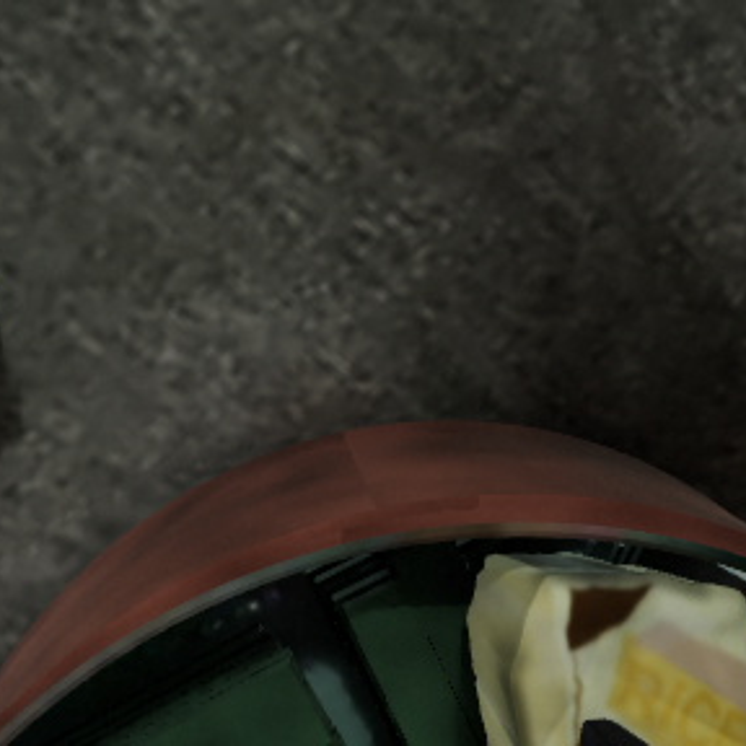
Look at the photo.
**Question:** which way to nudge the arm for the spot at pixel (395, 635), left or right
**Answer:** right

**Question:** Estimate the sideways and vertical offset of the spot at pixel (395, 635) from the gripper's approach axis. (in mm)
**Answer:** right: 23 mm / down: 31 mm

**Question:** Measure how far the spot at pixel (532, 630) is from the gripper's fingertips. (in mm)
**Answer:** 61 mm

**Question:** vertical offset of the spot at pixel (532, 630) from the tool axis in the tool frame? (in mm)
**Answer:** down: 13 mm

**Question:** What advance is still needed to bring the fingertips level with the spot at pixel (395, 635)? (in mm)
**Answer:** 69 mm

